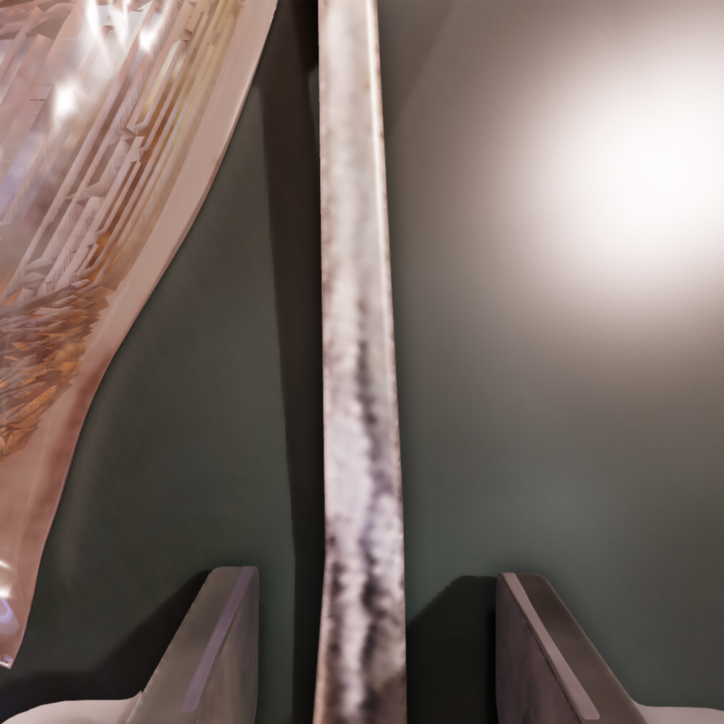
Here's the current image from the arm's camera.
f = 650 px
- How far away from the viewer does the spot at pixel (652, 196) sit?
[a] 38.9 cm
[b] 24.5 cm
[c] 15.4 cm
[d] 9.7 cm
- d
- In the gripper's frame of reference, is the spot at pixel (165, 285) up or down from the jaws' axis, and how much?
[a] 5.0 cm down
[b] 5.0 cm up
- b
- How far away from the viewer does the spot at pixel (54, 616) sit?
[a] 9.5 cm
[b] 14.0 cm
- a
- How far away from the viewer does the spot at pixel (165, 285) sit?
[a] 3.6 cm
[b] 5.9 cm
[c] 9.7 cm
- c
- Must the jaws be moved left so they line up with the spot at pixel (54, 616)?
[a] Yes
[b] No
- a
